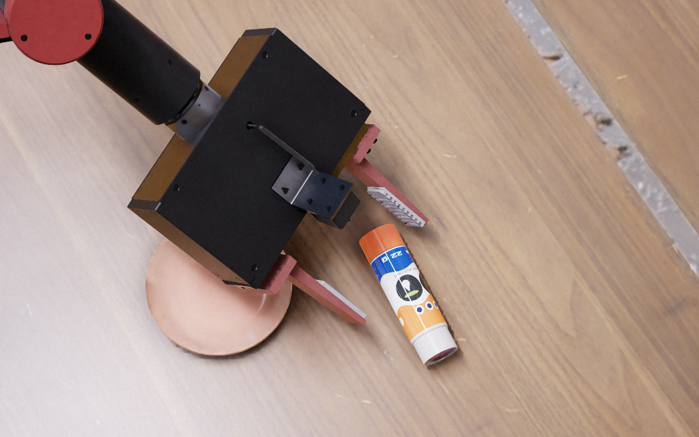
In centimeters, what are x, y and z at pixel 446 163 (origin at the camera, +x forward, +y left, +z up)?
(135.4, -6.7, 3.8)

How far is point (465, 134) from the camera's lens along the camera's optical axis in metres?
1.361

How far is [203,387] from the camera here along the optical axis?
1.308 metres

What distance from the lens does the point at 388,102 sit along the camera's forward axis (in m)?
1.369

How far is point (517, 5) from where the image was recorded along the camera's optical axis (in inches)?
54.74

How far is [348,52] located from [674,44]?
0.229 m

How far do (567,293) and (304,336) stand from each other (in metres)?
0.180

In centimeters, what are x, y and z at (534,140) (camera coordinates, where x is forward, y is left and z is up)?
(135.8, -12.8, 5.4)

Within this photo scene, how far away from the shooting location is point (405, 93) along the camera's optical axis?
1.371 m

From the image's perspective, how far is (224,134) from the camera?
120.8cm

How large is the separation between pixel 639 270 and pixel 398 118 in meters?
0.197

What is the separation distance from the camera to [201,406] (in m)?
1.304

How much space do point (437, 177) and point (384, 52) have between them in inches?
3.94

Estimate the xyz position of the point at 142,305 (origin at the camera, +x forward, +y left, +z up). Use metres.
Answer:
(1.326, 0.140, -0.059)

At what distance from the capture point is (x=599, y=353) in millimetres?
1310

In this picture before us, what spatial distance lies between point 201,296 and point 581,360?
0.259 meters

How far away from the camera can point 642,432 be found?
129.3cm

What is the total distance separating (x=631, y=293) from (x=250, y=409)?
0.878 feet
